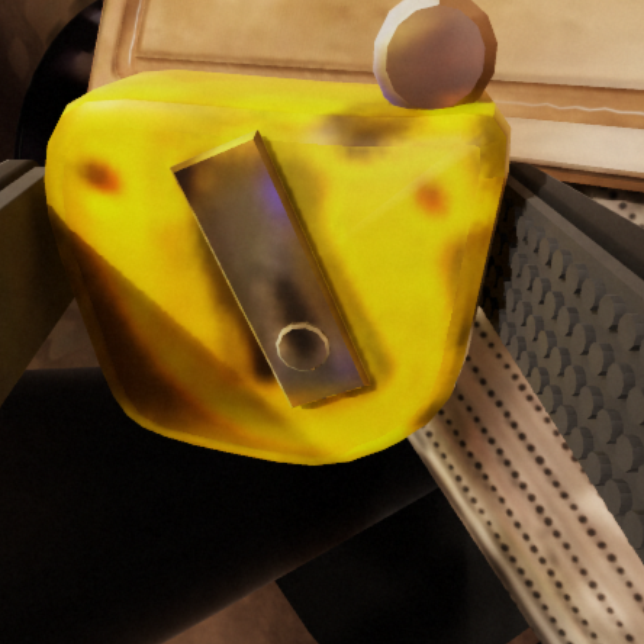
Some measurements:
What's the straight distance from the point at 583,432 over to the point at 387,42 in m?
About 0.047 m.
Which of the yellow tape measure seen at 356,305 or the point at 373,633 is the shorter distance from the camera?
The yellow tape measure seen at 356,305.
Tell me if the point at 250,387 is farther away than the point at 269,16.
Nope.
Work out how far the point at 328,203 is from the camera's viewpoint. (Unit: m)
About 0.081 m.
